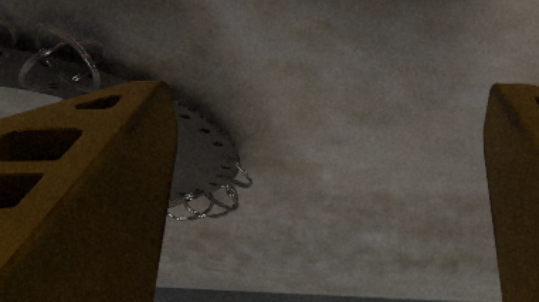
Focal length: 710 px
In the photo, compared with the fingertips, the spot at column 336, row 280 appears lower.
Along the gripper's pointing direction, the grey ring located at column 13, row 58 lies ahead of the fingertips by 66 mm.
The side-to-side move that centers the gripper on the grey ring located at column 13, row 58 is 90 mm to the left.
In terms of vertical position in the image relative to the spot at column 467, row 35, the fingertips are further down.
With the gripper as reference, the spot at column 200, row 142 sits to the left.
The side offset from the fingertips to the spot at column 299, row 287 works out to 32 mm to the left.
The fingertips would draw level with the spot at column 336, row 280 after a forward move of 183 mm.
